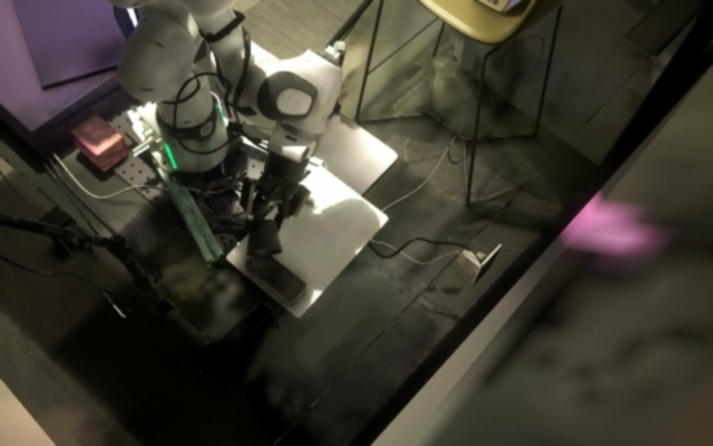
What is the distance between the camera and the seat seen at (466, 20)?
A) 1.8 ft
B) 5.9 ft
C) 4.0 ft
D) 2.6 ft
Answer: B) 5.9 ft
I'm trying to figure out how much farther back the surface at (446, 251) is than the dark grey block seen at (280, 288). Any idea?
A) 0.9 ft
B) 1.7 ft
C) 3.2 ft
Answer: C) 3.2 ft
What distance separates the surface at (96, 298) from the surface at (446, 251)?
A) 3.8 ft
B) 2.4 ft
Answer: A) 3.8 ft
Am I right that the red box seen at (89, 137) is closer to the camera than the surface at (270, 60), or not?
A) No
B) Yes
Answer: A) No
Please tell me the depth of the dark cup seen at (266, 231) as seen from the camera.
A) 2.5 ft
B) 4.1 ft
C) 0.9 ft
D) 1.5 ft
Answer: B) 4.1 ft
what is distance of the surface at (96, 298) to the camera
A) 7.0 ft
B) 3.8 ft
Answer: A) 7.0 ft
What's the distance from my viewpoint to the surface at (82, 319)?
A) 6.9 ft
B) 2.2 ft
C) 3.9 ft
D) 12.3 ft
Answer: A) 6.9 ft
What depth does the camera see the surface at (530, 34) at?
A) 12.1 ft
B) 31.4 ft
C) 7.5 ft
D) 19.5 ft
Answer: C) 7.5 ft
